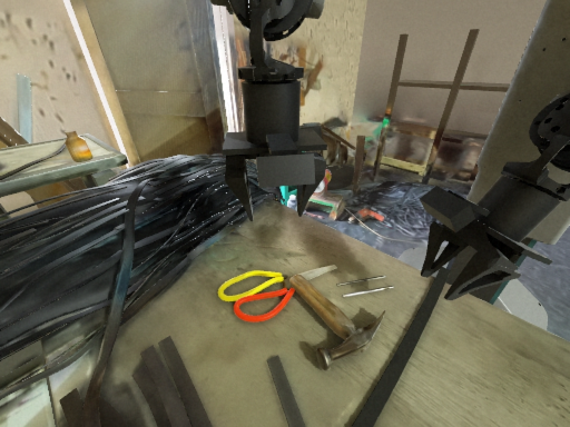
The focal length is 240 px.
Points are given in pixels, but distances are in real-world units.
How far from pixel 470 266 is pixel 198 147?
119.3 centimetres

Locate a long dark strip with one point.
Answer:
(155,360)

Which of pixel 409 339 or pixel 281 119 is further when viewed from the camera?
pixel 409 339

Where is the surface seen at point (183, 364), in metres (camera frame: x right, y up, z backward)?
(-0.134, -0.199, -0.320)

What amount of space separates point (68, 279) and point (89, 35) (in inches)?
48.87

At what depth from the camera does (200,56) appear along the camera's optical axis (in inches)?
38.14

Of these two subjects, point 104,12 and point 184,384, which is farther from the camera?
point 104,12

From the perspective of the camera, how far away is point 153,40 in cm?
100.4

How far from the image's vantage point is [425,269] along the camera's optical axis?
33.3cm

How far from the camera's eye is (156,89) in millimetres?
1115

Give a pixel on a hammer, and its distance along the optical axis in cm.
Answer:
[318, 305], 36.7 cm

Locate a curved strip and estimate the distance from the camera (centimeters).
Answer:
(129, 229), 44.3 centimeters

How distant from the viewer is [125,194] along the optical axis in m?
0.508

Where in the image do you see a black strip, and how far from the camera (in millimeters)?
(365,420), 266 millimeters

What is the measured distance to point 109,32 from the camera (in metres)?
1.047

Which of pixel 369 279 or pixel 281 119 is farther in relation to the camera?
pixel 369 279

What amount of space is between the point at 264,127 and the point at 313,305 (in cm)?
27.3

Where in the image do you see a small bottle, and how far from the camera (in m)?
[85, 154], 0.637 m

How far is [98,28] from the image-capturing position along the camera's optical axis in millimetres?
1052

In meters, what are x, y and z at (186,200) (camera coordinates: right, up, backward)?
(-0.230, 0.030, -0.568)

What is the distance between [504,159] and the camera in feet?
1.567

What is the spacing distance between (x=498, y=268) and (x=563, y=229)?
14.36 inches
